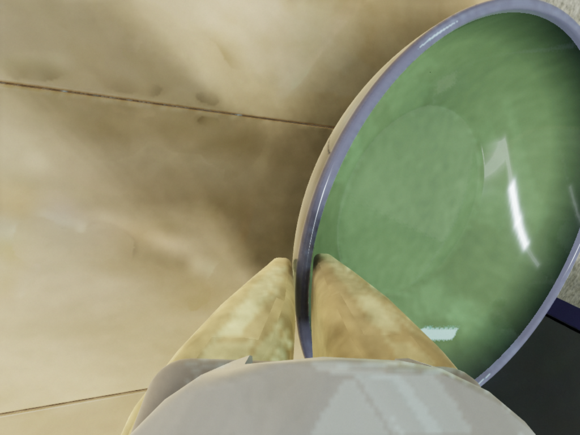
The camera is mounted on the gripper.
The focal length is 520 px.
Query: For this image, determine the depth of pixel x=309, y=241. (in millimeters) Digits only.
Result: 189
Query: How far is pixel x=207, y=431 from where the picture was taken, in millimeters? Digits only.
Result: 69
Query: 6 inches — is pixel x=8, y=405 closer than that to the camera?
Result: nope
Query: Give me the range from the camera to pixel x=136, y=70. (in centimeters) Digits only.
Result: 22
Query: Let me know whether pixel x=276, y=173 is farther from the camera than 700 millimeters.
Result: nope
